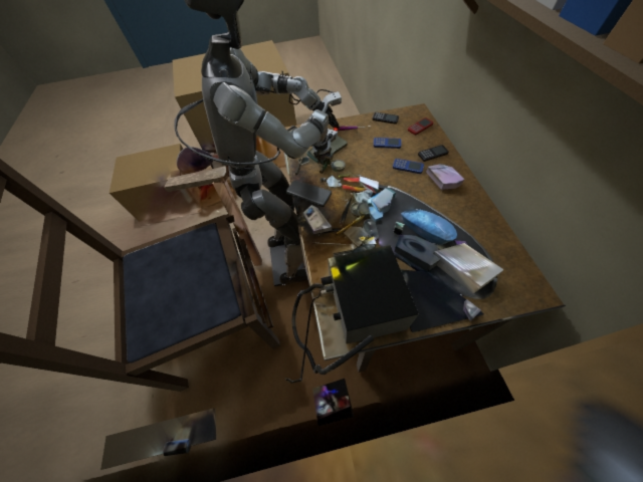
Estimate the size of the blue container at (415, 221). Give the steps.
Real size ≈ 17.3 cm
Edges: (404, 211), (453, 239)
Size in pixels = √((453 − 404)² + (239 − 211)²) = 56 px
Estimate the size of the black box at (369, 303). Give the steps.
Real size ≈ 22.2 cm
Edges: (357, 252), (377, 336)
Size in pixels = √((377 − 357)² + (336 − 252)²) = 86 px
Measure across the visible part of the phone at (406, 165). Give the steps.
Real size ≈ 10.9 cm
Edges: (394, 163), (422, 169)
Size in pixels = √((422 − 394)² + (169 − 163)²) = 29 px
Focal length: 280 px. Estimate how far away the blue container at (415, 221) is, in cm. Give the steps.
Depth = focal length × real size / size in pixels = 280 × 17.3 / 56 = 86.5 cm
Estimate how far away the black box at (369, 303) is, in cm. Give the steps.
Depth = focal length × real size / size in pixels = 280 × 22.2 / 86 = 72.3 cm
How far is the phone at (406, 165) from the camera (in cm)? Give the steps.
Depth = focal length × real size / size in pixels = 280 × 10.9 / 29 = 105.2 cm
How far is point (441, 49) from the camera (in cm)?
113.6
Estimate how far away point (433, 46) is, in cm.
118.4
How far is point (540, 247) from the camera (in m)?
0.877
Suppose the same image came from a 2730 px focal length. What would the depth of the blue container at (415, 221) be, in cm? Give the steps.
Depth = focal length × real size / size in pixels = 2730 × 17.3 / 56 = 843.4 cm
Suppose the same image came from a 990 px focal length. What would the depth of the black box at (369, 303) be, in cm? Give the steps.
Depth = focal length × real size / size in pixels = 990 × 22.2 / 86 = 255.6 cm
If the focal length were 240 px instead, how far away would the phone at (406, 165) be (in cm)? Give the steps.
Depth = focal length × real size / size in pixels = 240 × 10.9 / 29 = 90.2 cm
